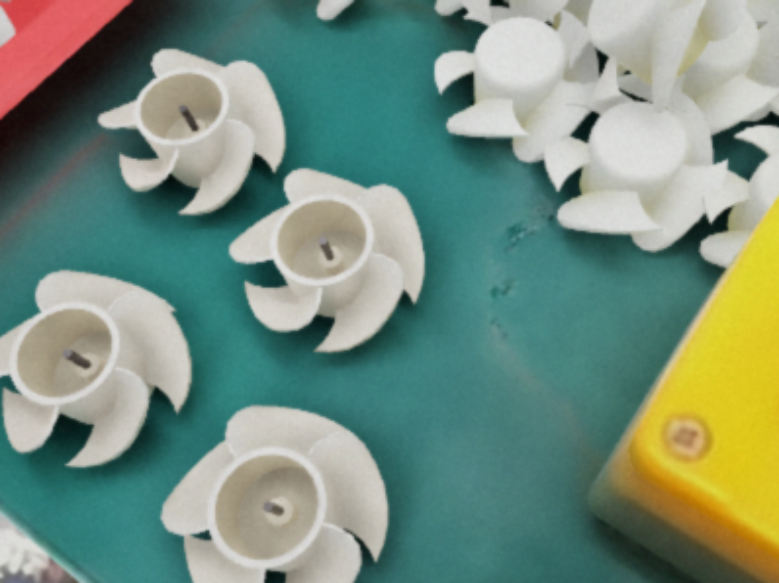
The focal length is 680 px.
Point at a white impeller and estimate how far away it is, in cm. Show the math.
Pixel: (87, 353)
Opposite edges: (4, 423), (168, 304)
Apparent size = √((168 - 4)² + (423 - 304)²) = 203 px
Actual size ≈ 4.8 cm
Depth = focal length · actual size / apparent size = 680 · 4.8 / 203 = 16.1 cm
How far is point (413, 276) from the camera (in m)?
0.172
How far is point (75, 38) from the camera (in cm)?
18.0
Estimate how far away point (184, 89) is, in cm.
18.4
